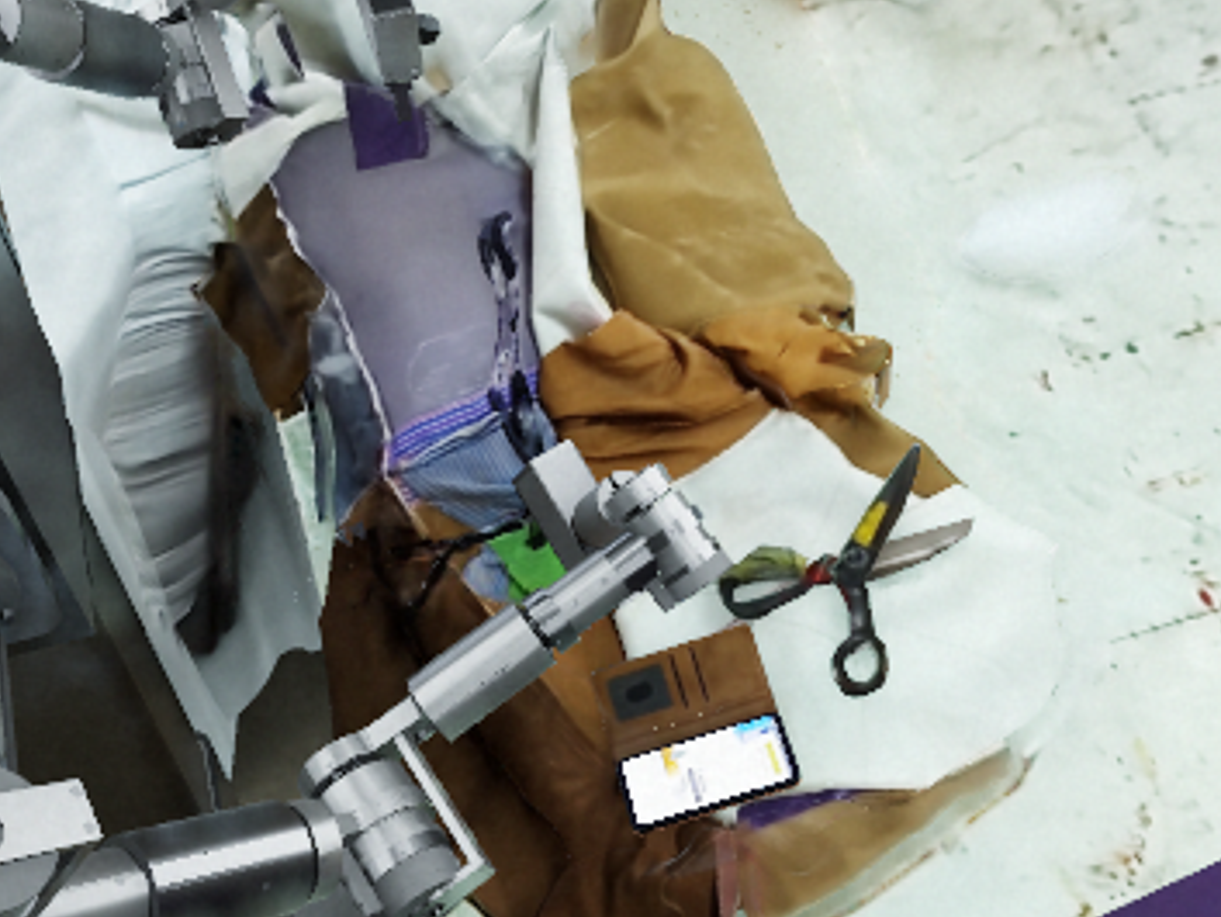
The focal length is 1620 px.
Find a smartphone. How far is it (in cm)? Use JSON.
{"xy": [690, 756], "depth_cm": 153.7}
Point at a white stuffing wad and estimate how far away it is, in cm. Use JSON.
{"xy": [1049, 233], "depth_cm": 194.8}
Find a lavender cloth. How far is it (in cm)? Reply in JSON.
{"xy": [413, 361], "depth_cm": 167.2}
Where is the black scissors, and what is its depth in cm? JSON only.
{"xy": [887, 510], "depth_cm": 162.2}
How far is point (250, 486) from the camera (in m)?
2.299
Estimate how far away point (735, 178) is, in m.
1.787
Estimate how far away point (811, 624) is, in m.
1.586
